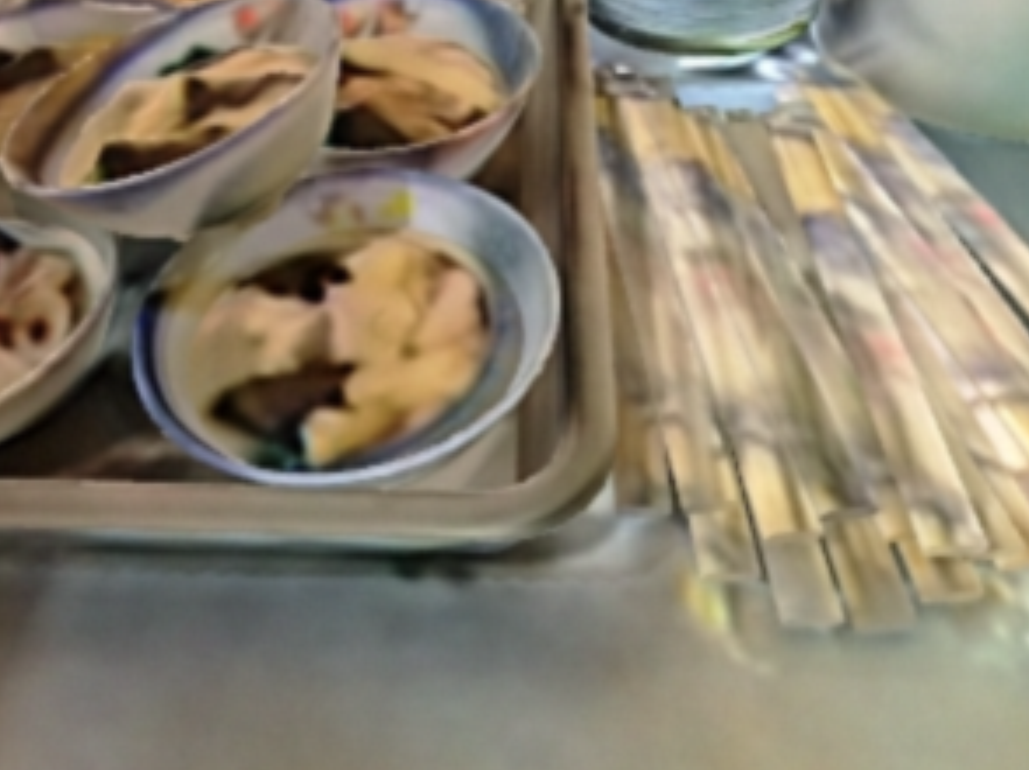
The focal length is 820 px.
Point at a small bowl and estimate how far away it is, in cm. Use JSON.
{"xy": [225, 78], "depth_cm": 29.6}
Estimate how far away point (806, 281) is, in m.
0.313
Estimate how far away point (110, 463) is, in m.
0.285
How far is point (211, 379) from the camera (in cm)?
25.7
